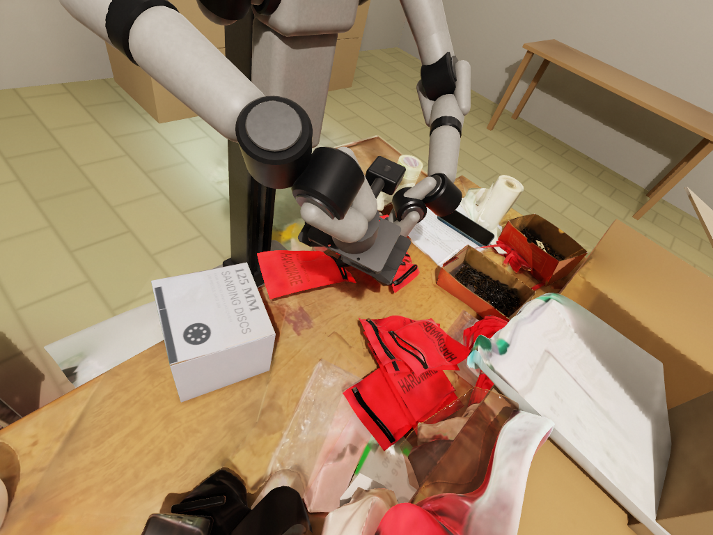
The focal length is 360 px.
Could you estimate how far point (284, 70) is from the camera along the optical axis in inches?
28.49

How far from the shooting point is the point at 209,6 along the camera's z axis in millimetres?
602

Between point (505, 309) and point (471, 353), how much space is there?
14.70 inches

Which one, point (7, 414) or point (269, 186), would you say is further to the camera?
point (7, 414)

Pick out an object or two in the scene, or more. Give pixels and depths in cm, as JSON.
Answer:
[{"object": "product box", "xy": [191, 311], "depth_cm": 56.1}, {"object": "red pouch", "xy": [291, 269], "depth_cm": 75.5}]

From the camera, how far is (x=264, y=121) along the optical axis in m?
0.30

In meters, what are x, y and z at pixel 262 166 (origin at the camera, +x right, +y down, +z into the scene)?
(-0.080, -0.085, 0.306)

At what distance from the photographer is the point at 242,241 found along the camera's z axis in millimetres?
1233

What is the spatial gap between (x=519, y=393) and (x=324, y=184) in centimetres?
41.3

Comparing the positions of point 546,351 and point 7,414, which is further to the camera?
point 7,414

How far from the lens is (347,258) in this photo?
446 mm

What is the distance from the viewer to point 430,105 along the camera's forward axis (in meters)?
0.78

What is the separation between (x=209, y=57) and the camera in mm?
308

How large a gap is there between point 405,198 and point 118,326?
2.889 feet

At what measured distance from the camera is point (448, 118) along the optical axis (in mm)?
724

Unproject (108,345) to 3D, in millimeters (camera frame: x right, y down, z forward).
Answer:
(-670, 212, 983)

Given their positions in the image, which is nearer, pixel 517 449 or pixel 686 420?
pixel 517 449

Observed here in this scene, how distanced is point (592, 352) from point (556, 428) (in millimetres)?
174
